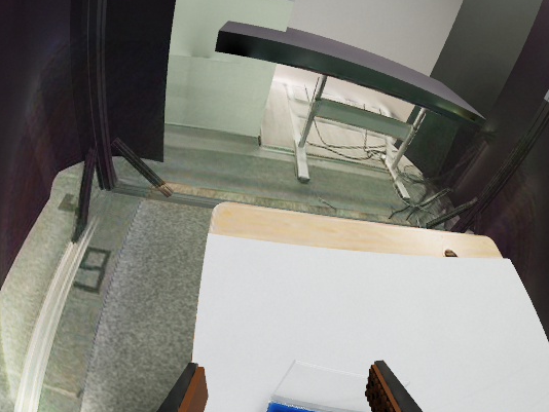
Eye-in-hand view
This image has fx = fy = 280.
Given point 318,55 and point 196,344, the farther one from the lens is point 318,55.
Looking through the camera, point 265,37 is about one hundred seven centimetres away.
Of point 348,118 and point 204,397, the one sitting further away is point 348,118.
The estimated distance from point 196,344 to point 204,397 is twenty-three centimetres.
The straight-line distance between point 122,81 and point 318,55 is eighty-five centimetres.
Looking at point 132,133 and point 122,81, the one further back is point 132,133.
